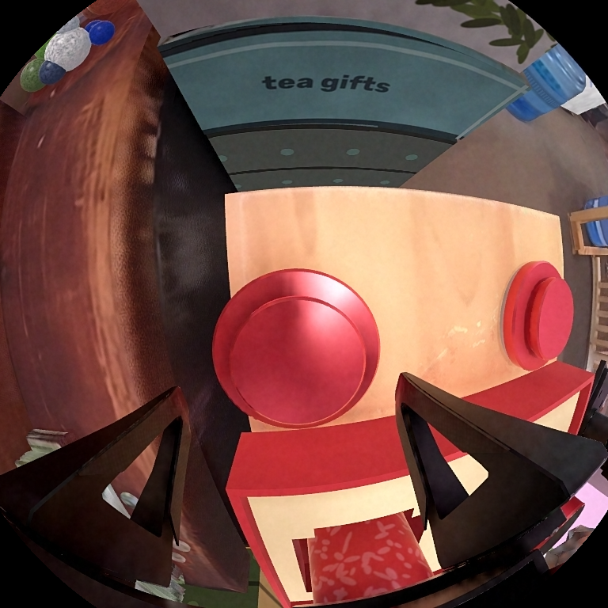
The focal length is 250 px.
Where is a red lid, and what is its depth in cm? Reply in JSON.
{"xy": [264, 366], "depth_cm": 11.8}
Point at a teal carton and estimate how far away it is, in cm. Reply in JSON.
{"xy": [302, 61], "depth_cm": 13.2}
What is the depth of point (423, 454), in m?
0.07
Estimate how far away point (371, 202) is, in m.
0.15
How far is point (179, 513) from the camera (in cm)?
6.2
